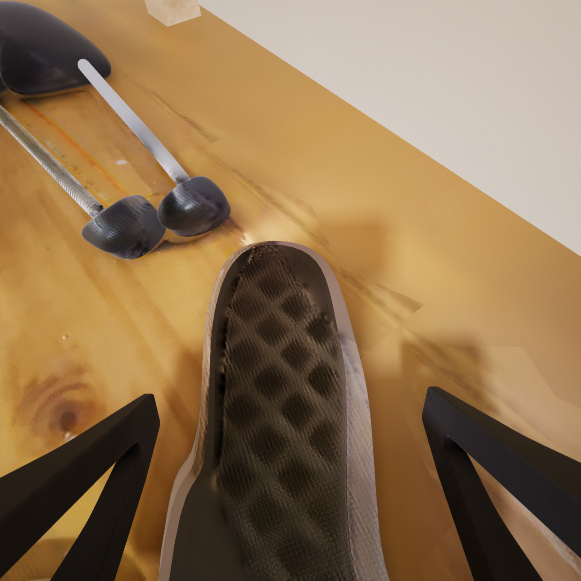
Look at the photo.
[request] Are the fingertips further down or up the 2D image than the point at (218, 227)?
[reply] down
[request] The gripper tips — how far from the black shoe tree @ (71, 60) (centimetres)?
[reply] 32.7
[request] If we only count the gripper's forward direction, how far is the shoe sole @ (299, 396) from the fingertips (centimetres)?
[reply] 1.8
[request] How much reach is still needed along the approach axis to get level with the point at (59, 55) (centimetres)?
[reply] 24.3
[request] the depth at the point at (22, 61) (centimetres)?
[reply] 26.2
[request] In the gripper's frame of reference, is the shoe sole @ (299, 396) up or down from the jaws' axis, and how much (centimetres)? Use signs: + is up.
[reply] -1.3
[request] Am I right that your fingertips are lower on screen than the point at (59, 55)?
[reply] yes
